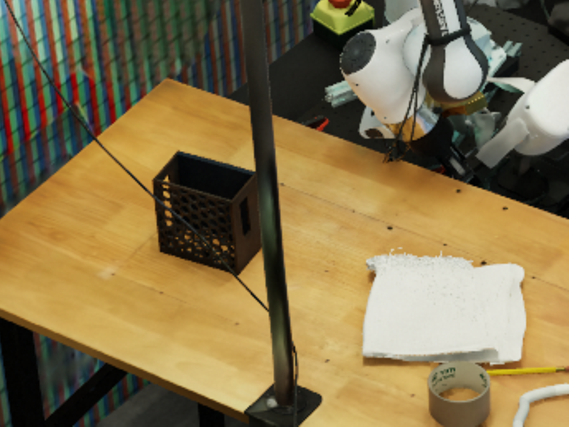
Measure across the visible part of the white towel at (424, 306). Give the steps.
Physical size ~ 22.1 cm
Edges: (367, 303), (526, 312)
Apparent size = sqrt((526 - 367)**2 + (312 - 303)**2) = 159 px
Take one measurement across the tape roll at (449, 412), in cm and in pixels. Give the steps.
Physical size ~ 8.3 cm
Edges: (429, 394), (491, 394)
Apparent size = 491 - 429 = 62 px
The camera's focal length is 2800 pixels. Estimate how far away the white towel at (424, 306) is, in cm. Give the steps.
Depth = focal length * physical size / apparent size = 2800 * 22.1 / 159 = 389.2 cm
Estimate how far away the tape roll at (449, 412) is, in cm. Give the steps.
Depth = focal length * physical size / apparent size = 2800 * 8.3 / 62 = 374.8 cm
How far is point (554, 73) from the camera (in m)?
4.232
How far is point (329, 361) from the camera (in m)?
3.905
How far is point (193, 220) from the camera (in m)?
4.075
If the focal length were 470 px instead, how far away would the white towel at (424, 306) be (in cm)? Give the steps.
Depth = focal length * physical size / apparent size = 470 * 22.1 / 159 = 65.3 cm
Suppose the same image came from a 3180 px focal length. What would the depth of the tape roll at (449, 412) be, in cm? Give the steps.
Depth = focal length * physical size / apparent size = 3180 * 8.3 / 62 = 425.7 cm
